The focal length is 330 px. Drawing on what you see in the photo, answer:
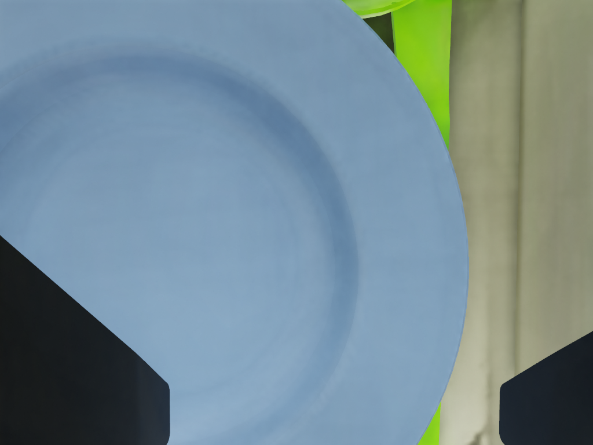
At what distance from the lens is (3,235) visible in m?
0.154

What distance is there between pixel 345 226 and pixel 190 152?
7.9 cm

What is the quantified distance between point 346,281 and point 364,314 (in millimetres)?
16

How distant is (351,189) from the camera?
0.130 m

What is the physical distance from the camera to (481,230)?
0.164m

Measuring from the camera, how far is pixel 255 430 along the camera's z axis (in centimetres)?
14.7

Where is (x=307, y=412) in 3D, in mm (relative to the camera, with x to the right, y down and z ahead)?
(5, 79, 138)

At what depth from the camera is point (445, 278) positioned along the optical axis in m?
0.128

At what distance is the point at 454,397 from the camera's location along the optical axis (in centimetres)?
17.0

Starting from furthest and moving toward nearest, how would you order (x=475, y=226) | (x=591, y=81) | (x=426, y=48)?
1. (x=475, y=226)
2. (x=426, y=48)
3. (x=591, y=81)

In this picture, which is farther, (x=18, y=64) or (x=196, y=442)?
(x=196, y=442)

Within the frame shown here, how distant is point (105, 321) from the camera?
159 mm

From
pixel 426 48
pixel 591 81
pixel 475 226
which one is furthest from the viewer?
pixel 475 226

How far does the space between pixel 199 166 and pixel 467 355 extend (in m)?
0.162

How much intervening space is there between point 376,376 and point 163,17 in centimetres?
16.2

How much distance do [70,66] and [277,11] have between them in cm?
8.6

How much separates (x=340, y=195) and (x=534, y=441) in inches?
3.70

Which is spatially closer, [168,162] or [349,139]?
[349,139]

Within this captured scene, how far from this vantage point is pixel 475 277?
6.51 inches

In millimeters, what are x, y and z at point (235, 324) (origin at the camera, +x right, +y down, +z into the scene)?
(-29, 49, 159)

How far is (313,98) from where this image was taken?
127 millimetres

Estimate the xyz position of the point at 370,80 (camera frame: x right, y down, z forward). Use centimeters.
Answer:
(2.8, -5.3, 12.4)
